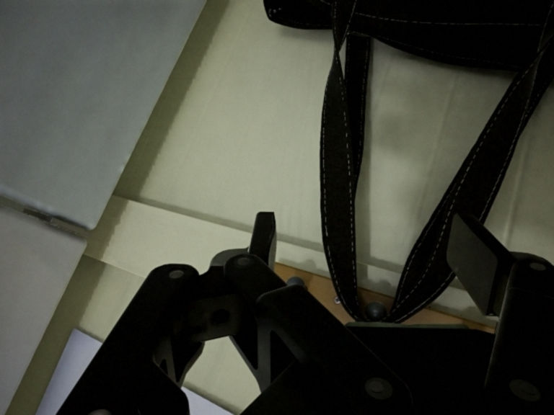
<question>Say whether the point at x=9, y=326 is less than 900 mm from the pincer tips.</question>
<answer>yes</answer>
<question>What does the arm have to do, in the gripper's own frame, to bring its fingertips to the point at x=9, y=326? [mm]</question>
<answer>332 mm left / 219 mm down / 194 mm forward</answer>
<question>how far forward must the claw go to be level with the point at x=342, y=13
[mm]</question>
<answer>356 mm</answer>
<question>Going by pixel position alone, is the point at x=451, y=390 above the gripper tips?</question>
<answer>no</answer>
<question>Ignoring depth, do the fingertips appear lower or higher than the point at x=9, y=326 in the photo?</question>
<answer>higher</answer>
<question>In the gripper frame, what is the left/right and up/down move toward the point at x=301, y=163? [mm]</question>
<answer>15 mm left / 75 mm down</answer>
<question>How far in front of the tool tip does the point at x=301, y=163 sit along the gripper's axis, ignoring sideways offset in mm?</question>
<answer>338 mm</answer>
